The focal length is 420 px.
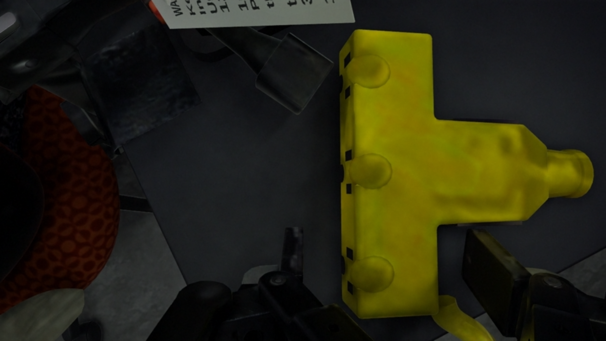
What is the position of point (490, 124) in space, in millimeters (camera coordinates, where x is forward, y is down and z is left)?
(163, -18, -73)

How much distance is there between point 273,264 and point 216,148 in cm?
5.9

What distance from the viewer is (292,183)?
19.2 cm

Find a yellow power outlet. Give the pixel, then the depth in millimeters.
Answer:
(436,179), 158 millimeters

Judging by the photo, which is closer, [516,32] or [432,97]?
[432,97]

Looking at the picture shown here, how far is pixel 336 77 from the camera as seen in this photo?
19.7cm

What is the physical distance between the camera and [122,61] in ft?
0.641

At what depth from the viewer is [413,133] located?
15.7cm

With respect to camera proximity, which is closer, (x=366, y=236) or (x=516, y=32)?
(x=366, y=236)

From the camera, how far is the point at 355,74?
15.4cm

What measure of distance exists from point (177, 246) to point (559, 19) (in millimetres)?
210

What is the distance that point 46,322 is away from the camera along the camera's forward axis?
0.347 m

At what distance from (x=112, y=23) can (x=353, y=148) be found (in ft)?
0.434

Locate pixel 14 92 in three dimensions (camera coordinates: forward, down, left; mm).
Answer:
(170, -32, 117)

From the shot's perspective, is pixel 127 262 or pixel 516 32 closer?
pixel 516 32

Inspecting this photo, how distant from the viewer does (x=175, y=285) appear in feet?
2.980

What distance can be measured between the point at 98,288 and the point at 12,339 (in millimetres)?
682

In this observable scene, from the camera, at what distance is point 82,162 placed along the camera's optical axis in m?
0.422
